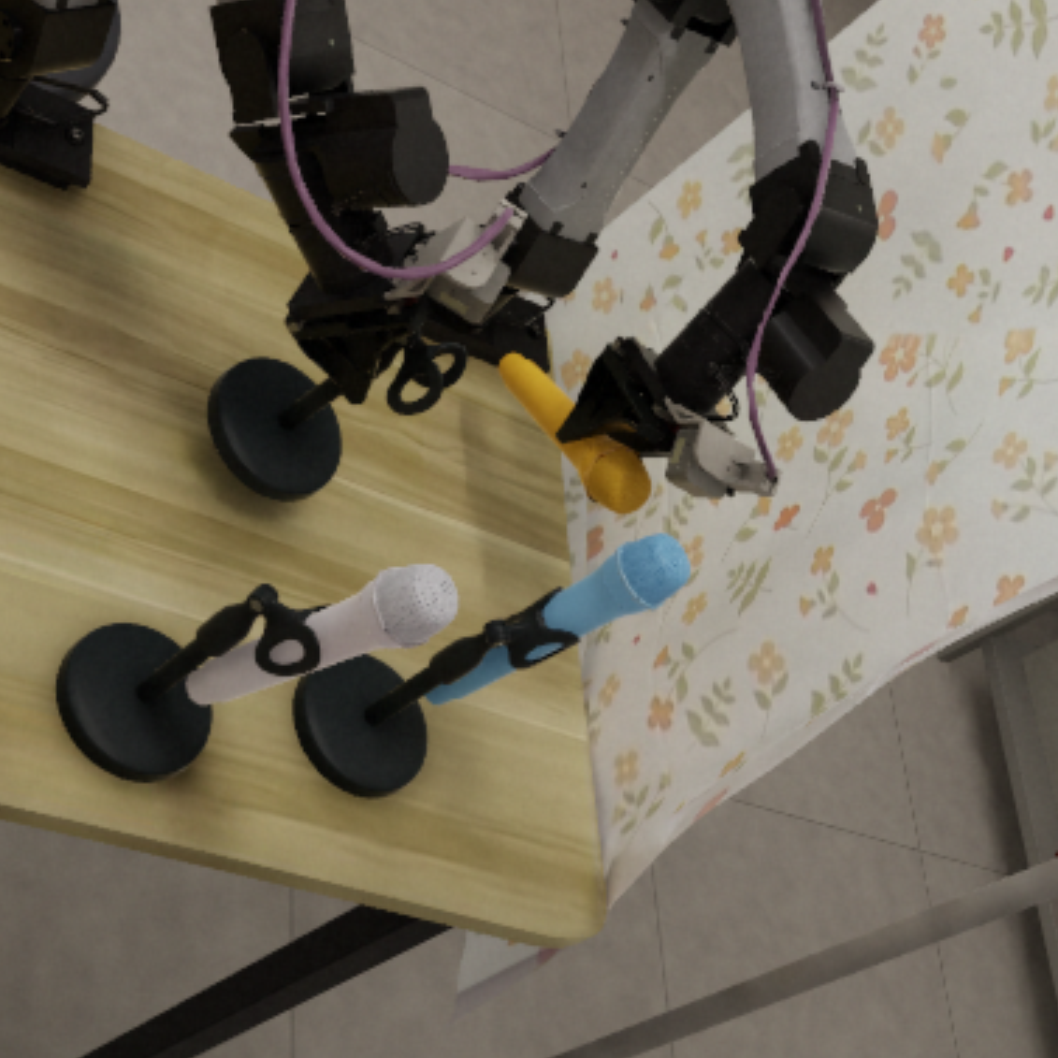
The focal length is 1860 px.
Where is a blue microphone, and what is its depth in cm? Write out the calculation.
Position in the image: (627, 579)
Opposite edges: (568, 631), (681, 544)
Apparent span = √((681 - 568)² + (631 - 544)²) = 143 px
True span ≈ 9.9 cm
Depth = focal length · true span / apparent span = 1860 · 9.9 / 143 = 128.8 cm
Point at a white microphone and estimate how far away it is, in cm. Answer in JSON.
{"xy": [394, 610], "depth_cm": 108.4}
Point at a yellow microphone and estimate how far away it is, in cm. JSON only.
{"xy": [615, 489], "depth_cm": 138.5}
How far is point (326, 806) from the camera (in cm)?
135.2
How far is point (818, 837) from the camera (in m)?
2.862
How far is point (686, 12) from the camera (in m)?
1.416
